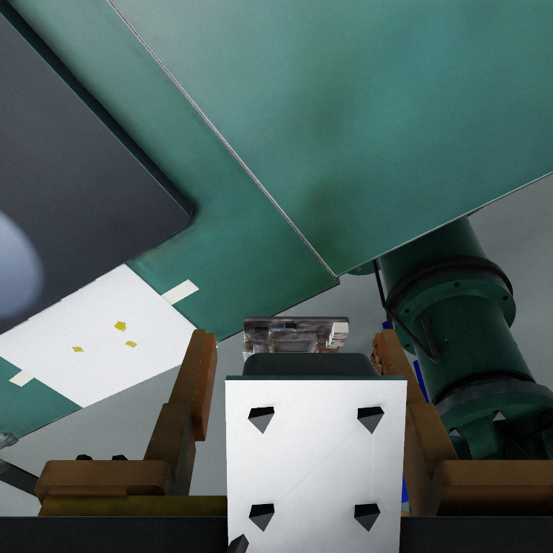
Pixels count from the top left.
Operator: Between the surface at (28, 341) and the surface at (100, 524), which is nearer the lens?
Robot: the surface at (100, 524)
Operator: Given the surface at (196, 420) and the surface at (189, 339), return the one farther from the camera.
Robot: the surface at (189, 339)
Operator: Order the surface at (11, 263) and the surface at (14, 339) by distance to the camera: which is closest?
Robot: the surface at (11, 263)
